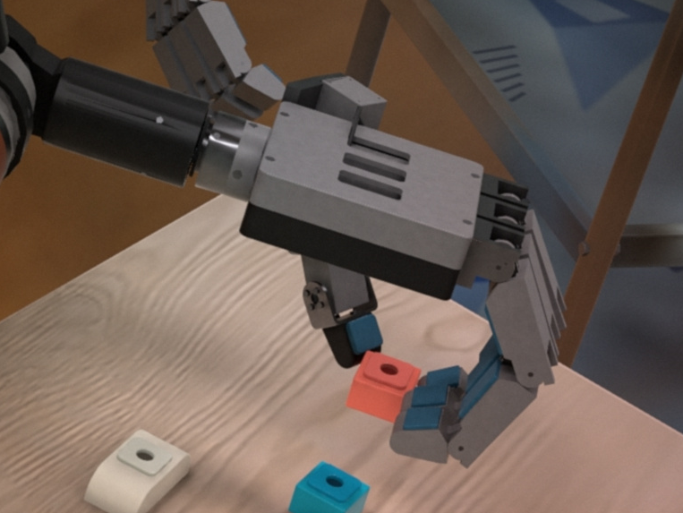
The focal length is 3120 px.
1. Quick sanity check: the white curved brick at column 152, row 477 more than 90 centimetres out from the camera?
Yes.
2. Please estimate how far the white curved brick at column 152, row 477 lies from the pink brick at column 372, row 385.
Close to 13 centimetres.
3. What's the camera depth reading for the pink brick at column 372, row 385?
Maybe 168 centimetres.
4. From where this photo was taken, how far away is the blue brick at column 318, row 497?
Maybe 171 centimetres.
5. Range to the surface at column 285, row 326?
189 centimetres.
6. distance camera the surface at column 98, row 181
Approximately 340 centimetres.
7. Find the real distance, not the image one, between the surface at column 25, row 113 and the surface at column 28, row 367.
Looks like 27 centimetres.
